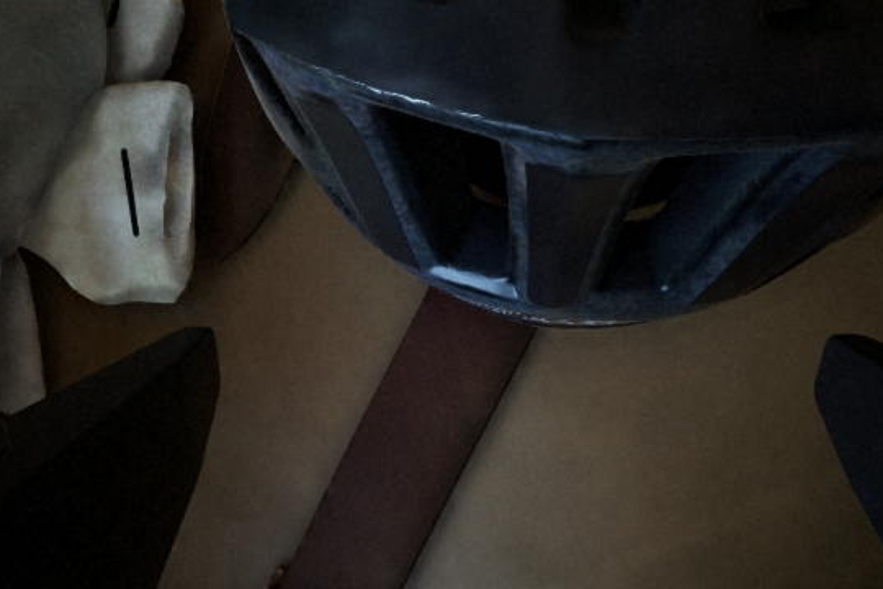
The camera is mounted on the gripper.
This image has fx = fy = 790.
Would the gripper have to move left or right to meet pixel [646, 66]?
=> right
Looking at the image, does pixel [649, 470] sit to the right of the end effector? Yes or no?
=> yes
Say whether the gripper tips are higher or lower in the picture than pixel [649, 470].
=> higher
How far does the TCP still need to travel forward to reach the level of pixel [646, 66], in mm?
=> about 34 millimetres
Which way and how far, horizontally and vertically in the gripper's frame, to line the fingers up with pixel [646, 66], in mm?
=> 22 millimetres right and 36 millimetres up
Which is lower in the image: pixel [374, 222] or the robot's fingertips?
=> the robot's fingertips
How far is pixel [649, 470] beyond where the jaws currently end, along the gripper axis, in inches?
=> about 4.5 inches
